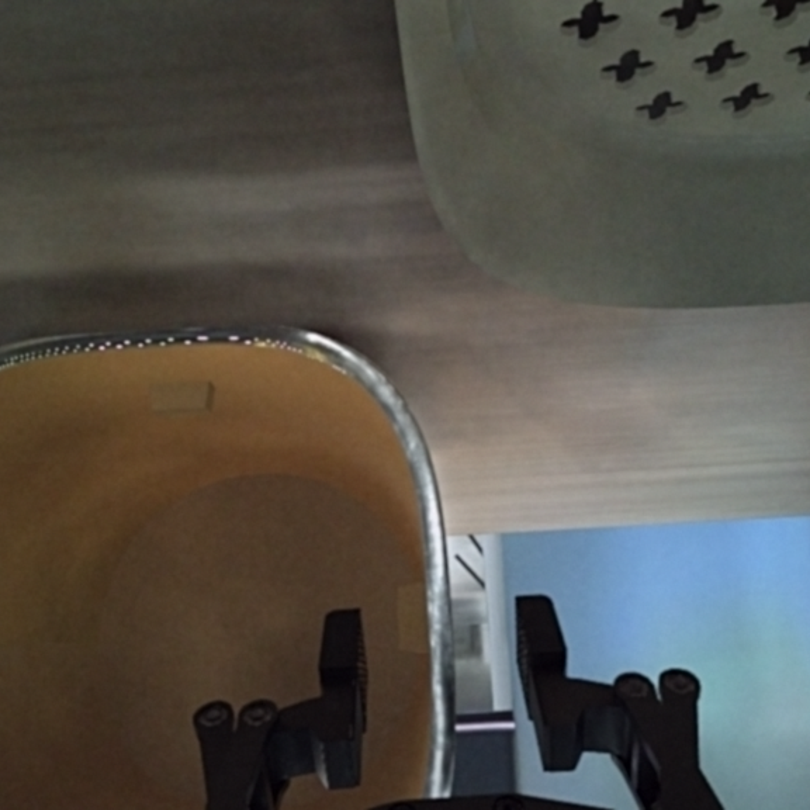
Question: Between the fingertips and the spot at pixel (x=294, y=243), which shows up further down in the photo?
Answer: the fingertips

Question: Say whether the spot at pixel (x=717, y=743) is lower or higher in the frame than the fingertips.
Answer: lower

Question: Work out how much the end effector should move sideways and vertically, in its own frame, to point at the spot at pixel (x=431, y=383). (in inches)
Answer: right 0.1 in, up 1.0 in

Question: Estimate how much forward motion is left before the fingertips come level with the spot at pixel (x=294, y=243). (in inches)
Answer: 0.9 in

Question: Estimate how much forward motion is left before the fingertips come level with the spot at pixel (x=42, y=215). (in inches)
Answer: 0.5 in

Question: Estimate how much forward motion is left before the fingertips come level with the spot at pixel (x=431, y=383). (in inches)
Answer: 3.5 in

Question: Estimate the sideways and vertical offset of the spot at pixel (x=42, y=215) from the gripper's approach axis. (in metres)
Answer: left 0.074 m, up 0.090 m

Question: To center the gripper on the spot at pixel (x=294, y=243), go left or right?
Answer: left

